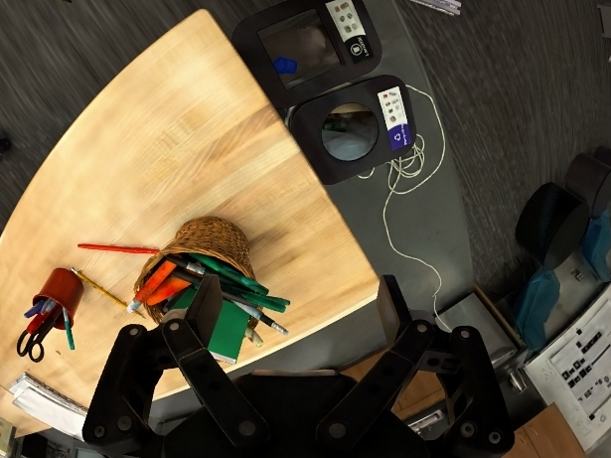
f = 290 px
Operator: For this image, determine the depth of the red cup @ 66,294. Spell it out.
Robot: Fourteen inches.
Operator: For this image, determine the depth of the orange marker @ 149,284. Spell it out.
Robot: Eleven inches.
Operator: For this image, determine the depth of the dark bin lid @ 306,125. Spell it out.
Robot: Thirty-two inches.
